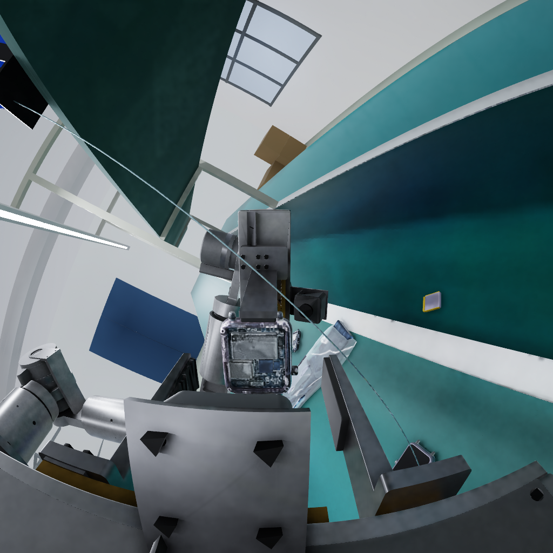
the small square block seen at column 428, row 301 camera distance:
13.3 inches
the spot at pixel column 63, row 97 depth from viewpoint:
5.7 inches
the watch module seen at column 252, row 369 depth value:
6.2 inches
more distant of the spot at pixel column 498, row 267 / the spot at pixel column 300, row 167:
the spot at pixel column 300, row 167
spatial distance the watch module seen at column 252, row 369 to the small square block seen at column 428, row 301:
11.1 inches
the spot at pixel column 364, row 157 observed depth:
28.4 inches
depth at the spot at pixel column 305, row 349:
22.3 inches
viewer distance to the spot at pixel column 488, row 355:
9.0 inches
